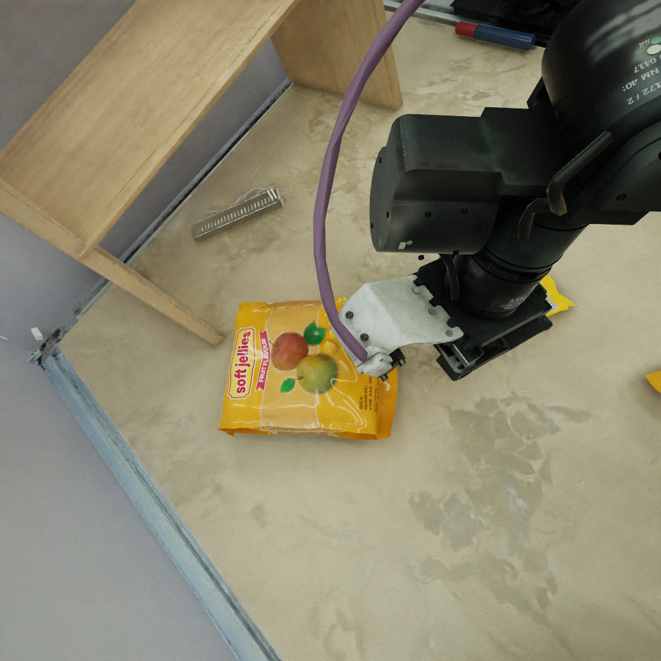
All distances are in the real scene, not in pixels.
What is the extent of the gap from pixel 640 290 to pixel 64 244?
489 millimetres

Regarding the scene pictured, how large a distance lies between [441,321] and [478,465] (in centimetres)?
15.5

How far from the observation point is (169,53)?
15.71 inches

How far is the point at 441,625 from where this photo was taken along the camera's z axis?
34.4 cm

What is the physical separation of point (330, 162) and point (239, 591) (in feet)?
1.270

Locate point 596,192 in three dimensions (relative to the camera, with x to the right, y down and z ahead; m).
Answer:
(0.112, -0.058, 0.180)

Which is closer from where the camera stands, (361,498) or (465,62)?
(361,498)

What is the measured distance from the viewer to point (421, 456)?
39.6 centimetres

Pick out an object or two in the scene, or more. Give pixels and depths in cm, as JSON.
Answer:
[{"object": "long narrow bar", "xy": [230, 217], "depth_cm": 56.8}, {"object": "blue cylinder", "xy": [528, 43], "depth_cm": 52.2}]

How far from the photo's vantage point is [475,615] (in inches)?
13.36

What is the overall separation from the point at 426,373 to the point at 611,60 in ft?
0.982

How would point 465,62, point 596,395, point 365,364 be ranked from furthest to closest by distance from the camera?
1. point 465,62
2. point 596,395
3. point 365,364

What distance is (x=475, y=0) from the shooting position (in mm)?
579

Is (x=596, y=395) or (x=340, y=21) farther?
(x=340, y=21)

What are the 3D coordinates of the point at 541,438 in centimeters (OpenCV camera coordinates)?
(18.3, 9.3, 37.1)

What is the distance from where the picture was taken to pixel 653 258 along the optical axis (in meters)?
0.397

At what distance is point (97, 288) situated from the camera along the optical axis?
0.649 m

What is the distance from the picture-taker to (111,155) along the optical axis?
1.210 feet
